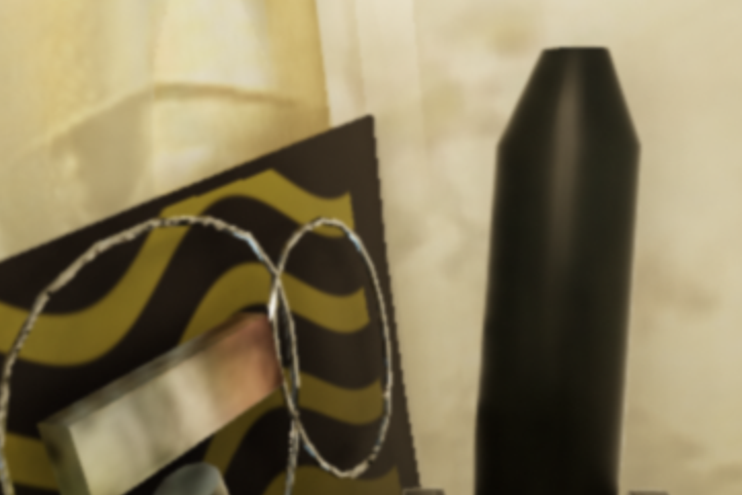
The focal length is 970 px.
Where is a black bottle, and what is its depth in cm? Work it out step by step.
Position in the image: (574, 413)
Opposite edges: (479, 384), (626, 394)
Span in pixels = sqrt((626 - 479)**2 + (394 - 384)**2) = 147 px
Real span ~ 2.3 cm
Depth = focal length * real span / span in pixels = 970 * 2.3 / 147 = 15.2 cm
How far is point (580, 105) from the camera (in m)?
0.142
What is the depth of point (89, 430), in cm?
11.1
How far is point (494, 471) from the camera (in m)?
0.157
